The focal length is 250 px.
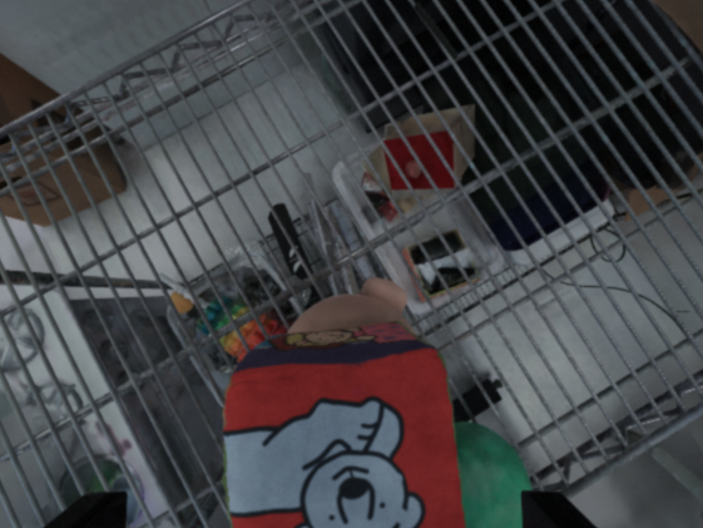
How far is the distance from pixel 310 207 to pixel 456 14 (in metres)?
0.639

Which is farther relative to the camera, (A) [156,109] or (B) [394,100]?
(B) [394,100]

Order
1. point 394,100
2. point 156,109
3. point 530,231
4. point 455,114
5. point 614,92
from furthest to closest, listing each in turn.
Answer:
point 394,100 > point 614,92 > point 530,231 > point 455,114 > point 156,109

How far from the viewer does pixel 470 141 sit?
18.02 inches

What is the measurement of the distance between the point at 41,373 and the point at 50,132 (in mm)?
492

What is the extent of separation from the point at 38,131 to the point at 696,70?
1.182 meters

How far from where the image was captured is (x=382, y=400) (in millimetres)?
84

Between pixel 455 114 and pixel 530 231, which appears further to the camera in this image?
pixel 530 231

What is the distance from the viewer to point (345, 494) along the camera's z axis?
0.264 ft

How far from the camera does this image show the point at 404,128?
1.508 ft

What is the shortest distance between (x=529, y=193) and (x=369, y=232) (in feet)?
1.234

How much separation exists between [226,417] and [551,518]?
8.8 centimetres

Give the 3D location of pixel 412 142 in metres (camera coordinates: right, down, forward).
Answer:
(0.098, -0.192, 0.414)

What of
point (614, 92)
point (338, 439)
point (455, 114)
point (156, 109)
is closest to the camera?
point (338, 439)

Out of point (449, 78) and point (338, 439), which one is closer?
point (338, 439)

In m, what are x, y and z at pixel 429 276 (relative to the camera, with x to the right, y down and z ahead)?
(0.178, 0.030, 0.583)

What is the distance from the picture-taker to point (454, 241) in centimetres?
61.1

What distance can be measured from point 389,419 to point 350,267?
2.312 feet

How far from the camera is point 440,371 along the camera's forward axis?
8.8cm

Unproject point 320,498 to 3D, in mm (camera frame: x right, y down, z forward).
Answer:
(-10, 77, 80)

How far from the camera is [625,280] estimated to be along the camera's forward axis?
231 mm

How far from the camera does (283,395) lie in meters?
0.083

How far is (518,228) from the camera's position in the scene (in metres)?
0.594
